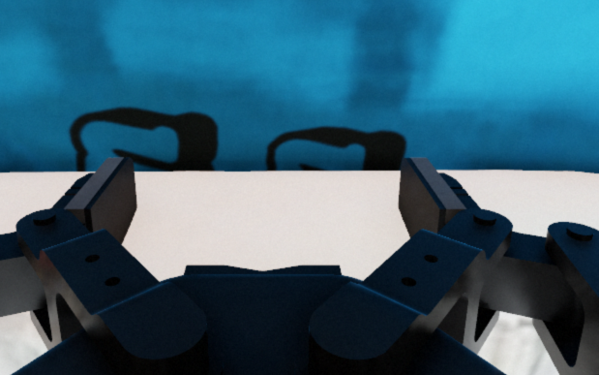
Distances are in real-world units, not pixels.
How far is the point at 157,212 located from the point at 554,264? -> 0.111 m
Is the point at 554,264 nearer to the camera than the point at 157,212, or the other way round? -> the point at 554,264
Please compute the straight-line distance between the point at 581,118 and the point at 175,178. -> 0.144 m
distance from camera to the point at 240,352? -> 0.081 m
